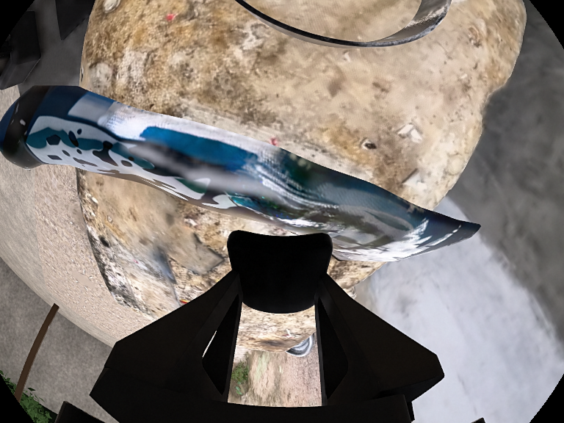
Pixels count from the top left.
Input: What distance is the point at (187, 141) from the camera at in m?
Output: The depth is 0.120 meters.
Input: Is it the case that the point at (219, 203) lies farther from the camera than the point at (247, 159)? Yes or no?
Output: yes
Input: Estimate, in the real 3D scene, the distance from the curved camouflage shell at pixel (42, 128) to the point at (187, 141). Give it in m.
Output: My estimate is 0.148 meters.
